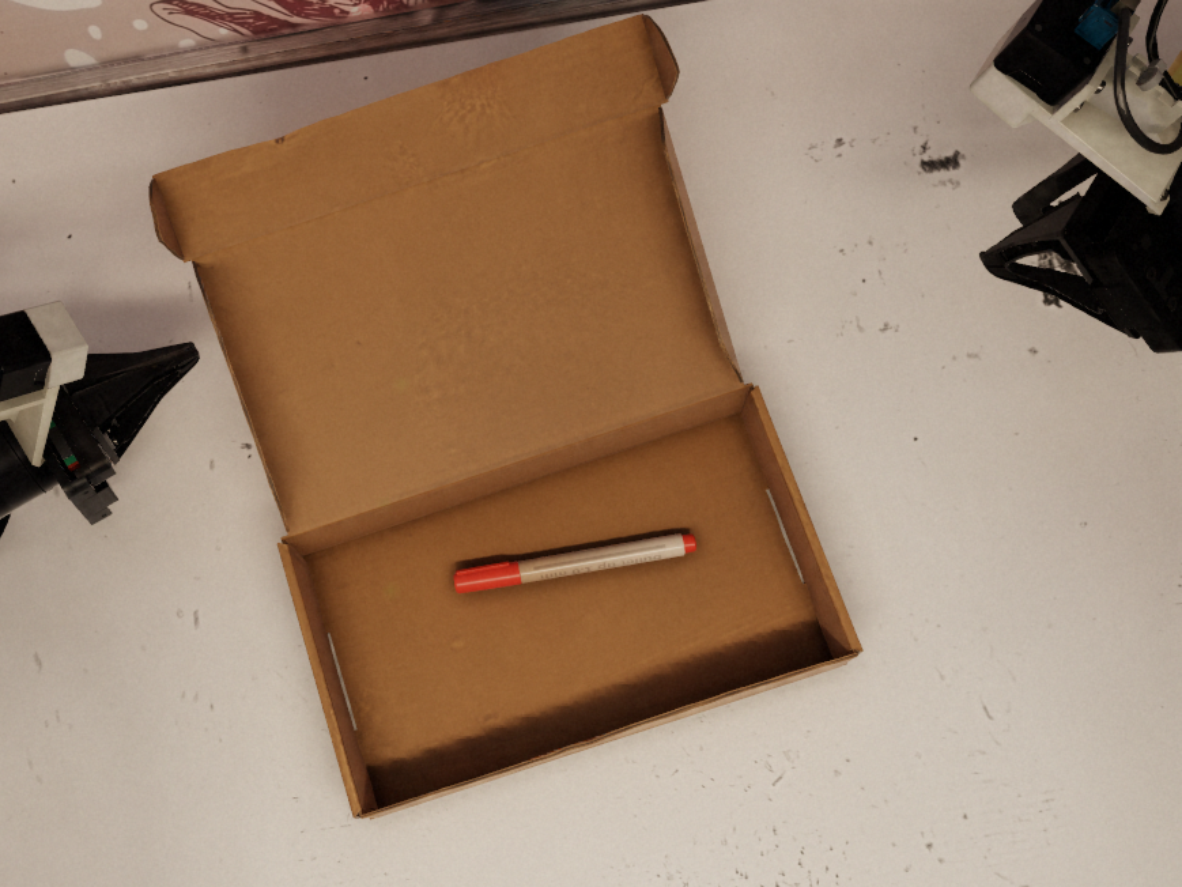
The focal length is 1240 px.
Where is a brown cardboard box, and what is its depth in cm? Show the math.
Position in the image: (397, 384)
Edges: (398, 93), (613, 740)
Apparent span = sqrt((613 - 398)^2 + (740 - 93)^2) = 682 px
Real span ≈ 37.4 cm
Depth = focal length * real span / apparent span = 1240 * 37.4 / 682 = 68.0 cm
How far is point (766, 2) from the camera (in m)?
0.80
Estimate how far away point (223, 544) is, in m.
0.75
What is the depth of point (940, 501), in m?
0.72
